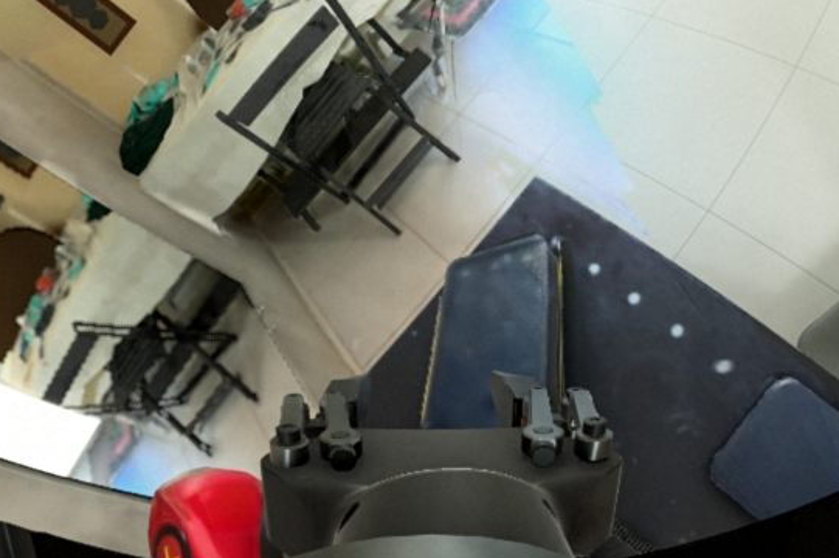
How far must you still advance to be level with the point at (734, 330)? 4.9 cm
For a student exercise: find the displacement, in the gripper frame, from the fingertips to the point at (642, 523). 13.4 cm right, then 11.3 cm down, then 2.7 cm forward
gripper to the point at (734, 330): go left or go right? Right
In the gripper's own coordinates, how far up or down is the point at (734, 330) from its approach axis? 0.3 cm up
